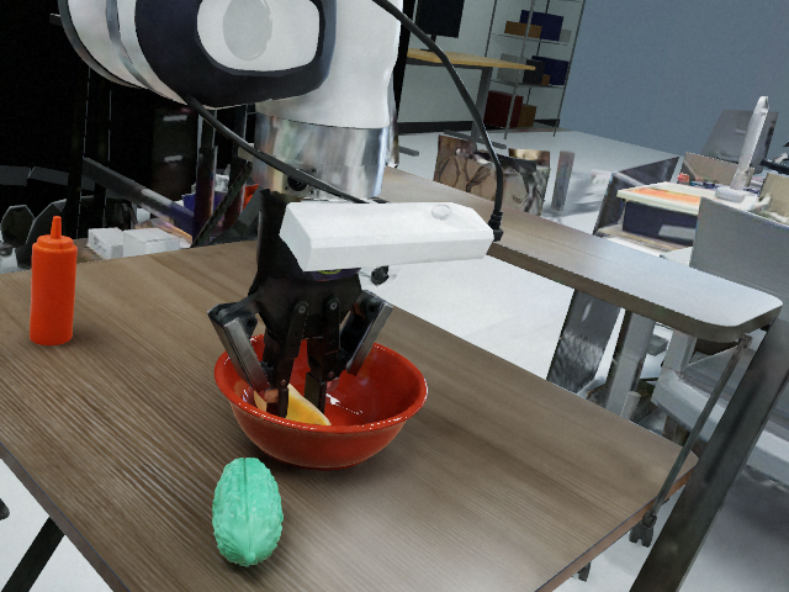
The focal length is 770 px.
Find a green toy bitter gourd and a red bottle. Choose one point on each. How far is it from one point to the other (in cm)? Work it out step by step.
Green toy bitter gourd: pixel (250, 501), depth ≈ 44.6 cm
Red bottle: pixel (52, 248), depth ≈ 64.6 cm
Difference across the image ≈ 25.9 cm
Depth difference = 64.6 - 44.6 = 20.0 cm
Distance = √(difference across the image² + depth difference²) = √(25.9² + 20.0²) = 32.7 cm
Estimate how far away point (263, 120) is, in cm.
48.1
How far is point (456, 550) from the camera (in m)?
0.494
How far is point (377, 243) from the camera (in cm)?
43.8
